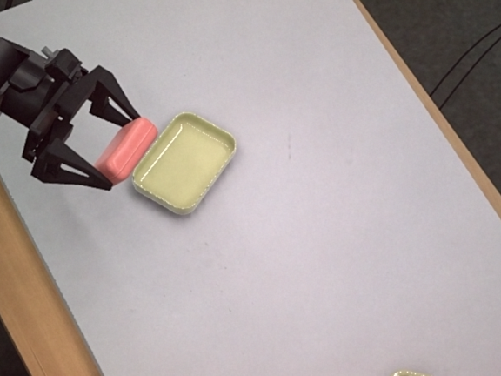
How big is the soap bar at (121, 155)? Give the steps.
Physical size ≈ 7.7 cm
Endpoints: (106, 177), (148, 120)
Size in the image = √((148 - 106)² + (177 - 120)²) = 71 px
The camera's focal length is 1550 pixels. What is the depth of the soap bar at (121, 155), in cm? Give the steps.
Depth = focal length · physical size / size in the image = 1550 · 7.7 / 71 = 168.1 cm
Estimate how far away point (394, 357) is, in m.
1.735
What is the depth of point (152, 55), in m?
1.911
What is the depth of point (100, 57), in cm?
190.3
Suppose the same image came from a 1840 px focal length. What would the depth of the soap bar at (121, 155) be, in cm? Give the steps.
Depth = focal length · physical size / size in the image = 1840 · 7.7 / 71 = 199.5 cm
